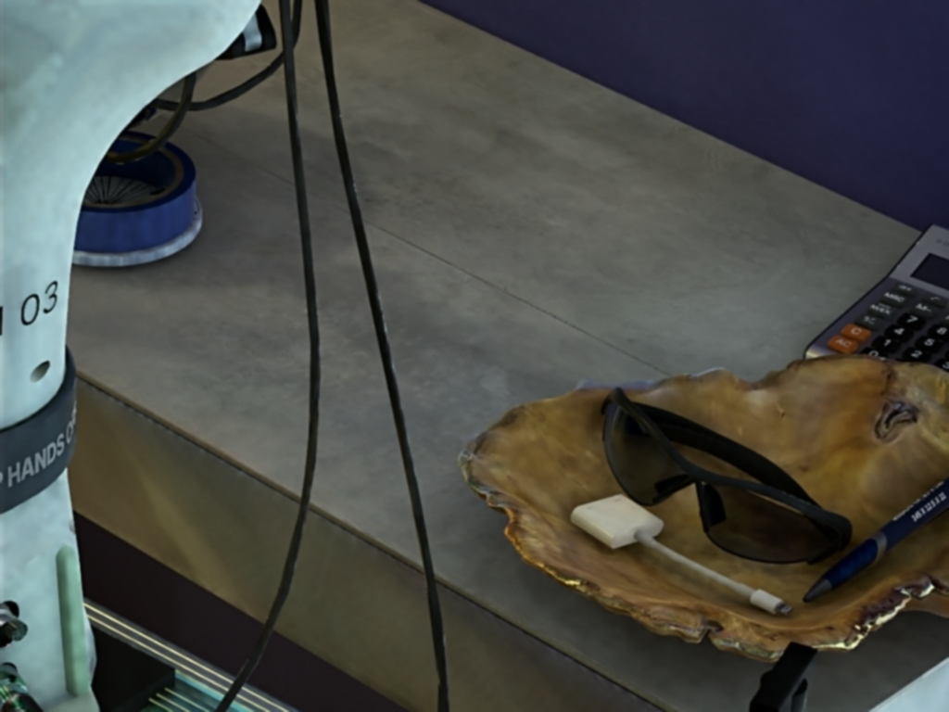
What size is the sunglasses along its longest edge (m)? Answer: About 0.13m, I think.
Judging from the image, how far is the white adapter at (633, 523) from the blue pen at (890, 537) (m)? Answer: About 0.12m.
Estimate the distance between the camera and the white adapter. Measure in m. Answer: 1.79m, roughly.
